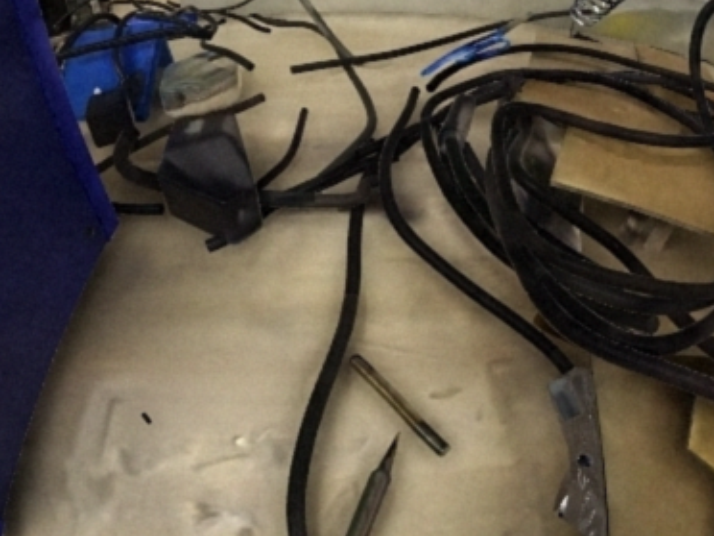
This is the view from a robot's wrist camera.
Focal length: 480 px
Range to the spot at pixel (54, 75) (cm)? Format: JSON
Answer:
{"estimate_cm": 14.3}
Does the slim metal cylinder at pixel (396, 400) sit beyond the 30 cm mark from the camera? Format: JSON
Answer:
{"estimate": false}
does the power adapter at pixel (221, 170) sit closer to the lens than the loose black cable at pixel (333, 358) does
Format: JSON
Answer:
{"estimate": false}
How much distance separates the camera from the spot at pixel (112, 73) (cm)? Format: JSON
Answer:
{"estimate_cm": 27.2}
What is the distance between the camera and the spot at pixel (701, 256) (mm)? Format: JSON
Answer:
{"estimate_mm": 203}
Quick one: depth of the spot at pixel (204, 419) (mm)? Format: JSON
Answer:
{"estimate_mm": 154}
